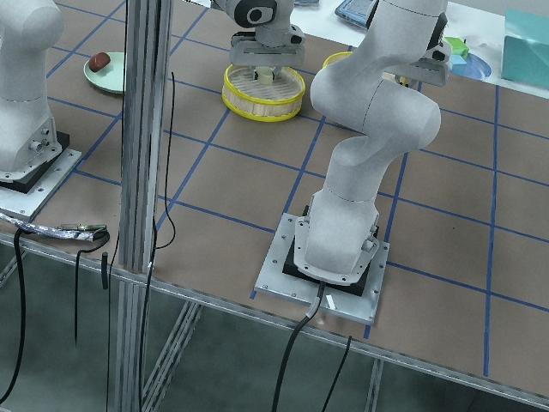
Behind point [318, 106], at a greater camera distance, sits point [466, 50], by 100 cm.
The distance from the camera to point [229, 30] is 238 cm.
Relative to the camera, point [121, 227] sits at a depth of 147 cm.
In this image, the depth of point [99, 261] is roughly 156 cm.
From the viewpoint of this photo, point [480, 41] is 280 cm away.
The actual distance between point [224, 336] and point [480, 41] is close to 144 cm.
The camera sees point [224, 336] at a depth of 236 cm.
